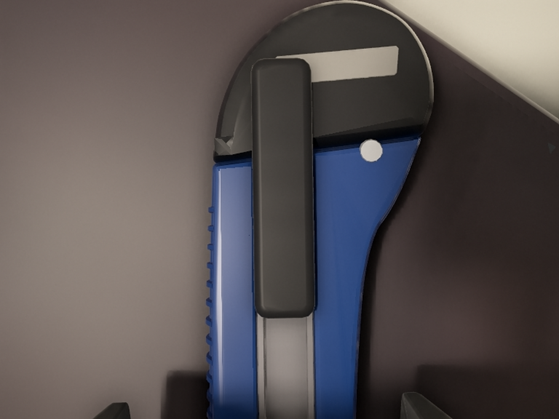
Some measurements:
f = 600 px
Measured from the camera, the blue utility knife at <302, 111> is 110 mm away.
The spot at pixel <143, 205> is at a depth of 128 mm.
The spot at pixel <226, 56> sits 128 mm from the camera.
